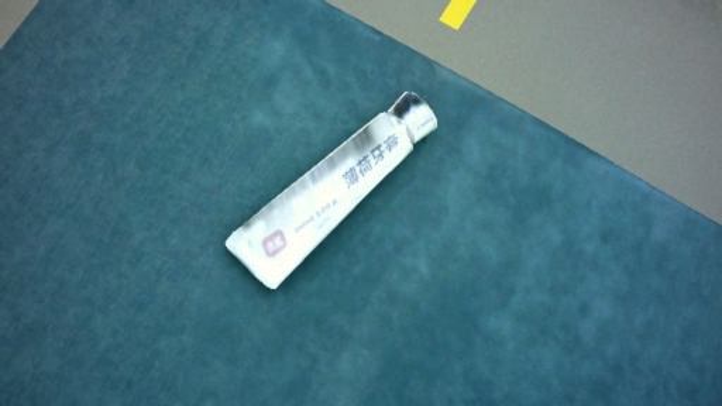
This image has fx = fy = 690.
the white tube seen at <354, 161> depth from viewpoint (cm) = 50.0
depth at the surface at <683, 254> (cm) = 53.9
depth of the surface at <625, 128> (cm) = 139.1
